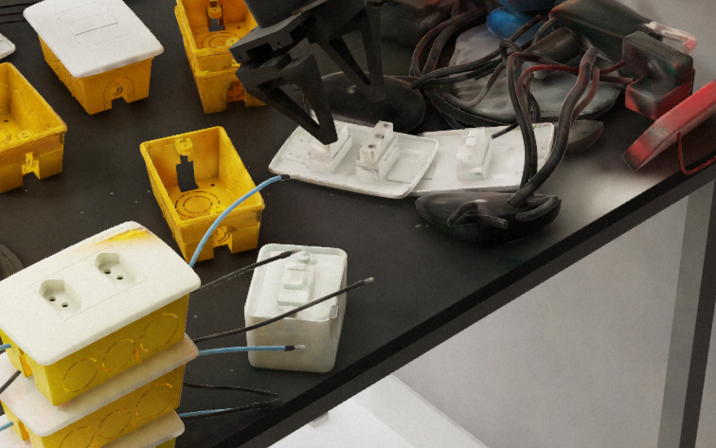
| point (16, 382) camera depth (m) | 1.20 |
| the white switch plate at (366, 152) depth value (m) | 1.51 |
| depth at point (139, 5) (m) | 1.75 |
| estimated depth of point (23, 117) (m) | 1.59 |
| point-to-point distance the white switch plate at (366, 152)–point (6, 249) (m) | 0.29 |
